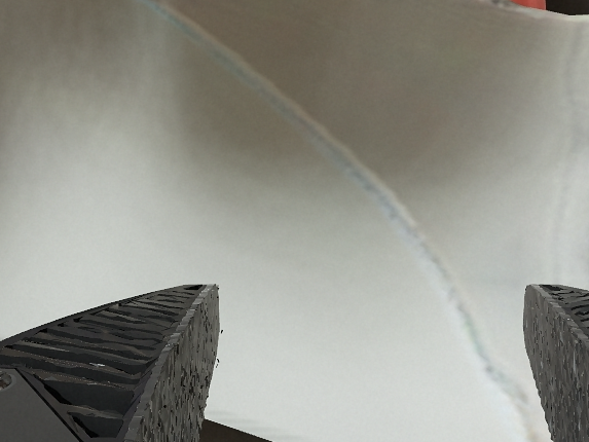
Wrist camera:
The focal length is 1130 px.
What's the camera's distance to the point at 255,305?
=> 30.9 cm.
Please report the distance between the lens and the point at 419,119.
=> 30.4 cm.
What's the distance to the point at 284,23 from the camera position?
=> 31.3 cm.
